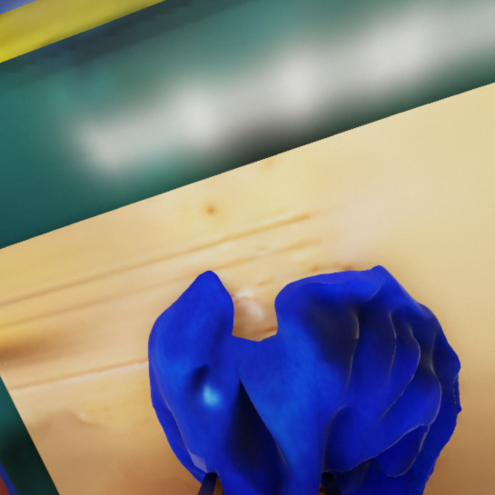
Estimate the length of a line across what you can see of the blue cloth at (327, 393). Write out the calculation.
Actual span ≈ 14.5 cm
Opposite edges: (168, 441), (457, 355)
Apparent span = √((457 − 168)² + (441 − 355)²) = 302 px
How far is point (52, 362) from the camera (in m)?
0.17
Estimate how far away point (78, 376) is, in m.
0.17
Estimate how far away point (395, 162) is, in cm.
13.1
